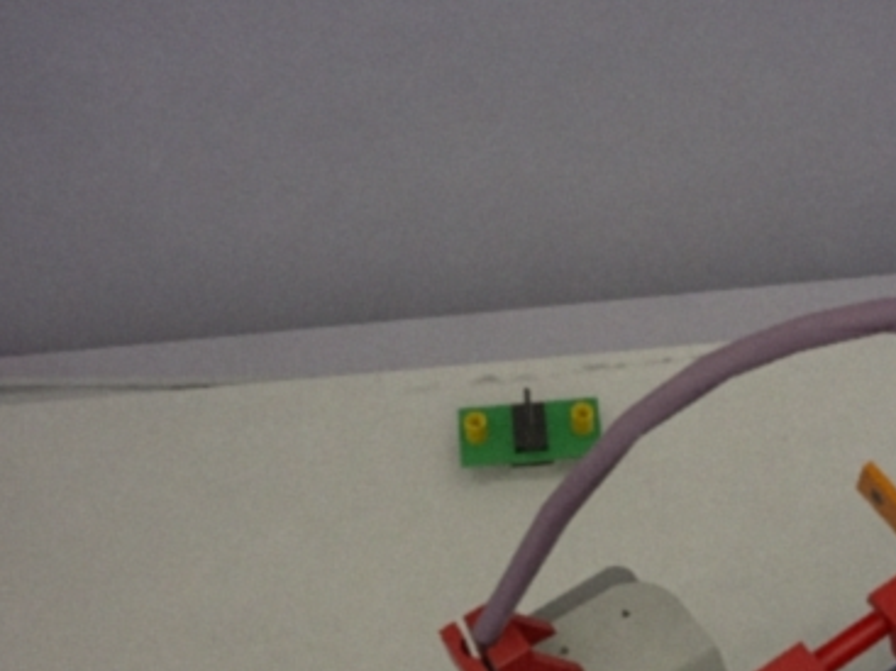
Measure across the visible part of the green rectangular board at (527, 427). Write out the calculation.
Physical size ≈ 8.3 cm
Opposite edges: (459, 431), (600, 424)
Apparent size = √((600 − 459)² + (431 − 424)²) = 141 px
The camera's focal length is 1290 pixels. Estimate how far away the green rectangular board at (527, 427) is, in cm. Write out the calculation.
Depth = focal length × physical size / apparent size = 1290 × 8.3 / 141 = 75.9 cm
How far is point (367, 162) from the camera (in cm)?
75.5
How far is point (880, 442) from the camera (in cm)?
78.5
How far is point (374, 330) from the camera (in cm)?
88.7
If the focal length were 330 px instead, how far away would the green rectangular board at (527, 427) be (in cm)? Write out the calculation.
Depth = focal length × physical size / apparent size = 330 × 8.3 / 141 = 19.4 cm
